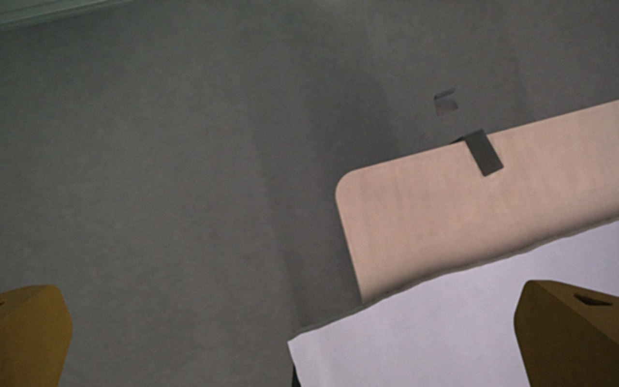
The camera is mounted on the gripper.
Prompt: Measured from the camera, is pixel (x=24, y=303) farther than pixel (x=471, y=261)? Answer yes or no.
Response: No.

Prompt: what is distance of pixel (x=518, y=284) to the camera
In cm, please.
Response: 40.1 cm.

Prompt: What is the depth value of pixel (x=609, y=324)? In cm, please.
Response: 7.1 cm.

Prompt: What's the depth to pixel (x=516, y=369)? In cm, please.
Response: 39.7 cm.

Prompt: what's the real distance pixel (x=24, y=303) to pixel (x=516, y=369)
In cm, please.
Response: 42.0 cm.

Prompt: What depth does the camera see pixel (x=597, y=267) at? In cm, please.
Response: 40.1 cm.

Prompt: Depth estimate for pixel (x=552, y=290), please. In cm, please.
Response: 8.5 cm.

